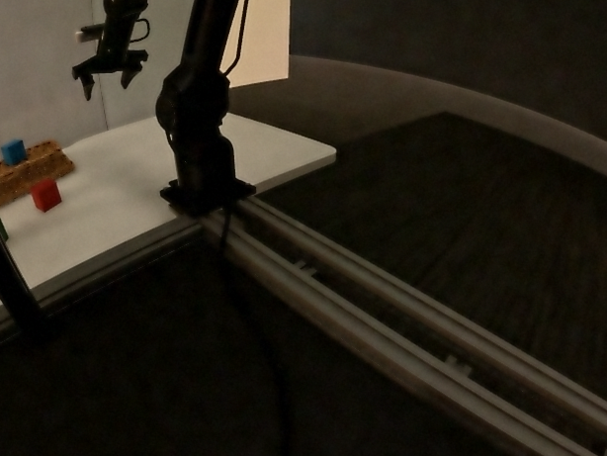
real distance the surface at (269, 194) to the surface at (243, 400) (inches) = 77
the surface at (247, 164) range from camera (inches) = 30
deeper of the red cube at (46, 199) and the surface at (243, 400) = red cube at (46, 199)
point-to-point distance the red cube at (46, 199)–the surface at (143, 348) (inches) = 19
